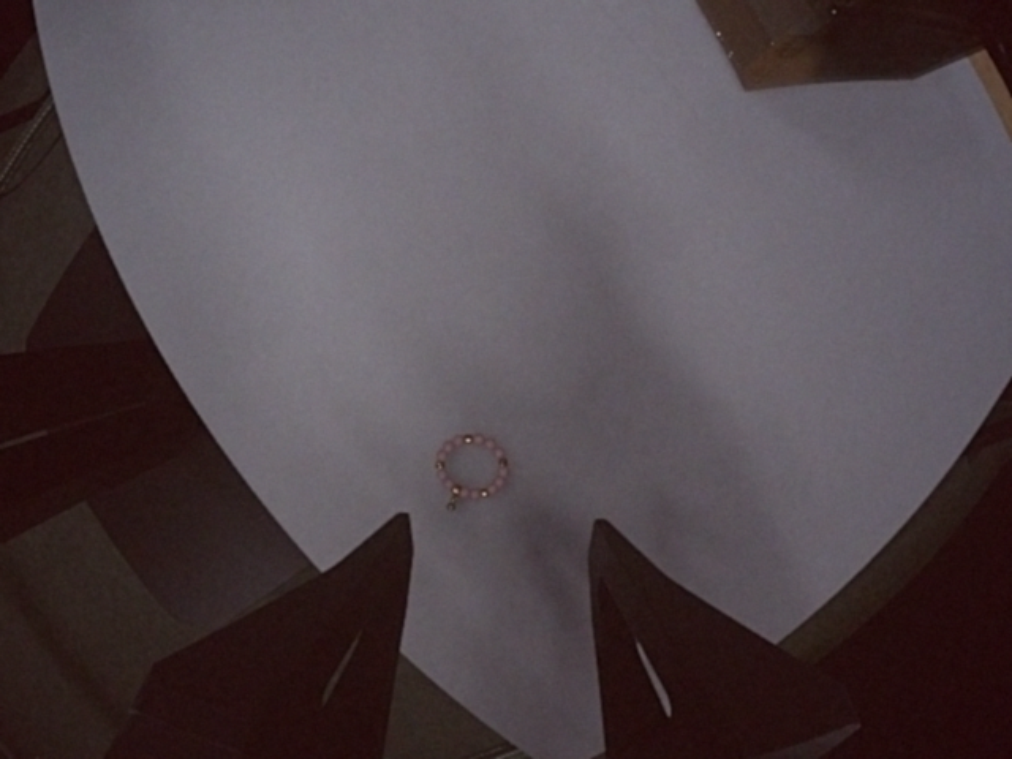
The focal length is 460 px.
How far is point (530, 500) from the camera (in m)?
0.171
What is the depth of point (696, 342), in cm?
16.5
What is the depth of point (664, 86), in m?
0.152
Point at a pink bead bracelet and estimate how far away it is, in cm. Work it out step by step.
Location: (453, 486)
Endpoints: (438, 478), (505, 457)
Span in pixels = √((505 - 438)² + (478 - 457)²) = 70 px
Actual span ≈ 2.6 cm
Distance = focal length · actual span / span in pixels = 460 · 2.6 / 70 = 17.1 cm
